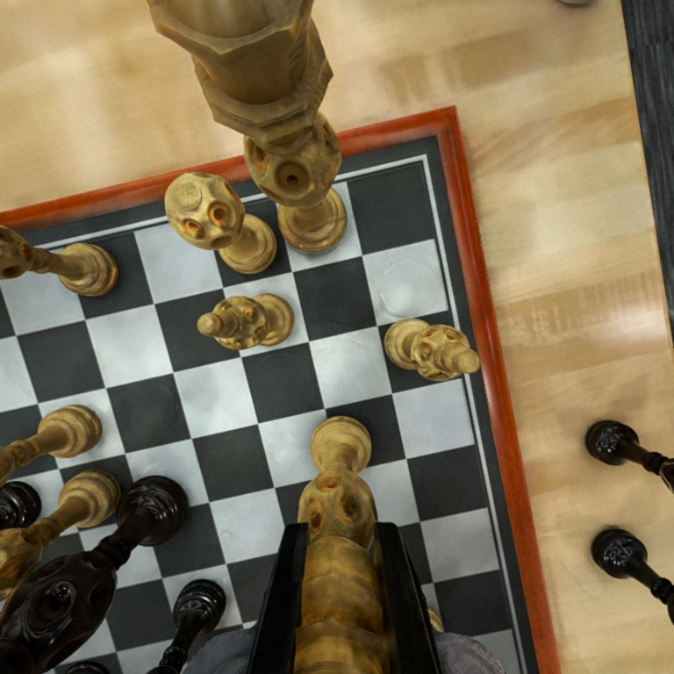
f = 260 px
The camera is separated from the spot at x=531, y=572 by 15 cm.
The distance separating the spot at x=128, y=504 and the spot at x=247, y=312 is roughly 13 cm.
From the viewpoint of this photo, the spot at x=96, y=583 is 10 cm away.
